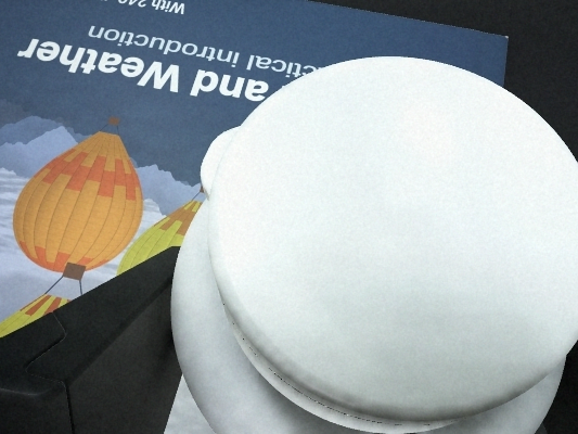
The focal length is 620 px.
The picture puts the spot at pixel <339, 265> at a depth of 6 cm.
The picture puts the spot at pixel <525, 431> at a depth of 8 cm.
The picture puts the spot at pixel <105, 157> at a depth of 20 cm.
The picture puts the spot at pixel <401, 41> at a depth of 23 cm.
The picture puts the spot at pixel <86, 397> at a depth of 6 cm.
The picture puts the spot at pixel <227, 330> at a depth of 8 cm.
The spot at pixel <416, 67> has a depth from the camera of 7 cm.
The estimated distance from the spot at pixel <525, 431> to the spot at pixel <105, 157> is 16 cm.
